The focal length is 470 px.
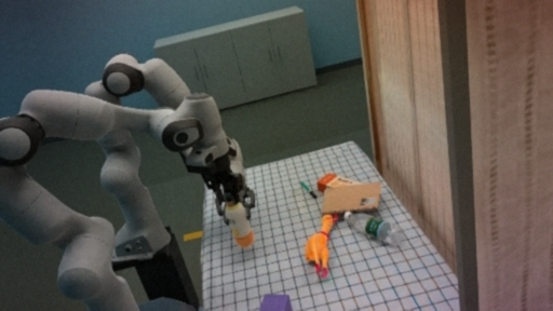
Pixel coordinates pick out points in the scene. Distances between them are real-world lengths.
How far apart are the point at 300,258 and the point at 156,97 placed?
27.56 inches

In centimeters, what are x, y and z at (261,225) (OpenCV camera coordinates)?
(-5.5, 26.1, 174.9)

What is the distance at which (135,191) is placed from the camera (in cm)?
158.4

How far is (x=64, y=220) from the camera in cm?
108.2

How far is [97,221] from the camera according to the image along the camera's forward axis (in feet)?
3.900

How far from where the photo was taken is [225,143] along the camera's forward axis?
1310mm

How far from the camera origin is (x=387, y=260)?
1.438 metres

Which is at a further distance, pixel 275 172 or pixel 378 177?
pixel 275 172

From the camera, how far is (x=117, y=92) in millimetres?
1399

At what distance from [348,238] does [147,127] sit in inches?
29.56

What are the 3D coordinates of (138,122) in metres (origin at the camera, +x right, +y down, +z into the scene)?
(-0.377, -0.090, 1.279)

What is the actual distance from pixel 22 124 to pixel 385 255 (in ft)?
3.499

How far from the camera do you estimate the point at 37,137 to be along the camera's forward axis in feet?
3.289

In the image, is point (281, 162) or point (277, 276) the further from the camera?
point (281, 162)

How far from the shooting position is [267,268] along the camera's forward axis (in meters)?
1.523

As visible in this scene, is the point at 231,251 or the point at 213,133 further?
the point at 231,251

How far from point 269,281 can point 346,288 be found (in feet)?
0.807

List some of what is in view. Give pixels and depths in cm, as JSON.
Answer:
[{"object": "brown spiral notebook", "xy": [354, 203], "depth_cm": 166.3}, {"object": "clear water bottle", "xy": [385, 234], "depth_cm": 148.0}, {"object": "orange juice bottle", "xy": [238, 229], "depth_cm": 152.3}, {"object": "rubber chicken", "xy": [315, 251], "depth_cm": 146.4}]
